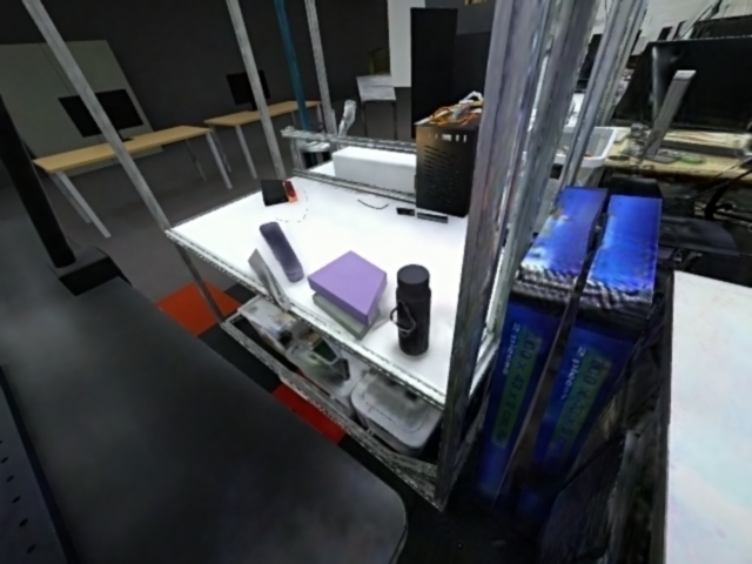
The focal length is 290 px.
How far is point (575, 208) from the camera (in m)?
0.665
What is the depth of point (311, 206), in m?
1.499
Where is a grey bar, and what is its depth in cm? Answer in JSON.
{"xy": [262, 273], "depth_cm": 100.3}
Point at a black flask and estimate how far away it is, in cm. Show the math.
Pixel: (416, 337)
Endpoints: (392, 309), (429, 310)
Size in the image = sqrt((429 - 392)**2 + (310 - 309)**2) = 37 px
Real size ~ 8.3 cm
Distance from the camera = focal length * real size / size in the image = 290 * 8.3 / 37 = 65.1 cm
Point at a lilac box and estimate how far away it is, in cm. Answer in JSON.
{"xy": [357, 283], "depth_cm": 84.0}
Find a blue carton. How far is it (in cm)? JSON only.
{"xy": [517, 366], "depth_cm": 61.6}
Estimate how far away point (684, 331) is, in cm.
56.2
